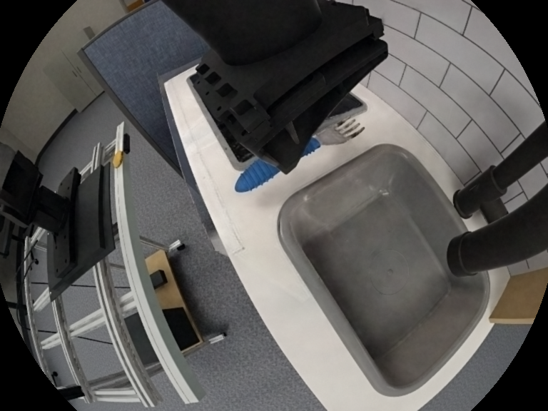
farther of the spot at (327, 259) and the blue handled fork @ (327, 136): The spot at (327, 259)
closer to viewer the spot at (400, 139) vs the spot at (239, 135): The spot at (239, 135)
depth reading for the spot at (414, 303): 0.181 metres
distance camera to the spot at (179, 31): 0.287 metres
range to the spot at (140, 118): 0.418 metres
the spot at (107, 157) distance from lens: 0.302 metres
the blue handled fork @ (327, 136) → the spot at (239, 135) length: 0.121 metres
